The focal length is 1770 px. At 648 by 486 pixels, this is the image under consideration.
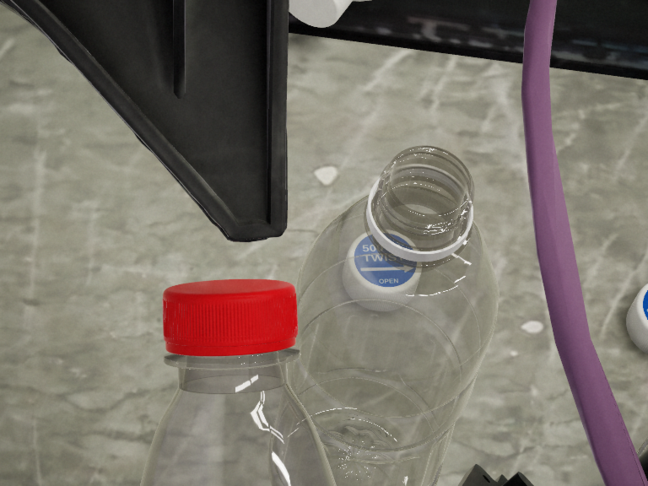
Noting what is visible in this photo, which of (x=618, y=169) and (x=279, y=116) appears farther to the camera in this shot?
(x=618, y=169)

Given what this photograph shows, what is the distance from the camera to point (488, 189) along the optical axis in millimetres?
744

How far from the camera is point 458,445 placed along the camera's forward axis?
0.678 meters

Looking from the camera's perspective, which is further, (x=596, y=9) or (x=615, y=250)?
(x=596, y=9)

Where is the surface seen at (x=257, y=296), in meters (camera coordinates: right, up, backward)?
(-0.015, -0.012, -0.401)

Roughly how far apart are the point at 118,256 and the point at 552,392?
0.180 metres

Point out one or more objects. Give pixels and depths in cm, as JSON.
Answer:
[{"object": "red cap", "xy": [275, 323], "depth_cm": 40.4}]

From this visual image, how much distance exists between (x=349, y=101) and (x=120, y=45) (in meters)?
0.389

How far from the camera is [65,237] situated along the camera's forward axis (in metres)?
0.704

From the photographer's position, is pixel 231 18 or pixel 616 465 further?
pixel 231 18

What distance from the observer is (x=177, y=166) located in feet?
1.225

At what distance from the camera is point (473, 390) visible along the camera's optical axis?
0.692 m

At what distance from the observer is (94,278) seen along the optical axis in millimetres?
696

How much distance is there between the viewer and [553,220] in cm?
33.5

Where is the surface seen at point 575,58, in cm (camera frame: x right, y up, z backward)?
(11.2, 8.2, -78.6)

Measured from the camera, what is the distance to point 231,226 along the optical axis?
0.377m

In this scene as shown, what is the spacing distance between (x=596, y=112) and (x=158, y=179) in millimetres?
196

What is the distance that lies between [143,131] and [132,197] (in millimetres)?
350
